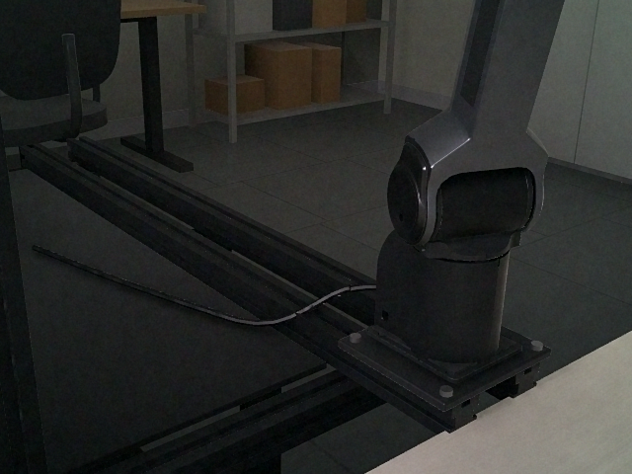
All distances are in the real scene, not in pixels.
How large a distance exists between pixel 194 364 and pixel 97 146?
0.601 meters

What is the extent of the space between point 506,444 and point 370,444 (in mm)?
1244

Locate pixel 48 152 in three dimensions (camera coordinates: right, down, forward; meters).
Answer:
(-0.382, -0.121, 1.112)

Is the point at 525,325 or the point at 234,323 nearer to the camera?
the point at 234,323

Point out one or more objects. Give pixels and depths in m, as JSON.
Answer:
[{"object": "thin dark strip", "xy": [233, 320], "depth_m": 0.703}]

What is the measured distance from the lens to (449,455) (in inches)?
21.22

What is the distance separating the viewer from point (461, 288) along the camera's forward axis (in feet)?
1.819

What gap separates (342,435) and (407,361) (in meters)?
1.241

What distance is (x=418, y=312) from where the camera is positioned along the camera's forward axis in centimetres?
57.9

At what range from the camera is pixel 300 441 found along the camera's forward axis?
23.81 inches

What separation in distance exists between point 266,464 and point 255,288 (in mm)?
195

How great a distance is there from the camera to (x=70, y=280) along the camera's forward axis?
78.1 centimetres

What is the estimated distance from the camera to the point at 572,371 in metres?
0.643

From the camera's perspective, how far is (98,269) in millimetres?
808

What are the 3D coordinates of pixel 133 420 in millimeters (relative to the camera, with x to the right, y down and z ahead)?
(-133, 134, 569)

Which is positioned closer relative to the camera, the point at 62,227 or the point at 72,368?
the point at 72,368

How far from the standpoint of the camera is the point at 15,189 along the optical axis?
3.397 ft
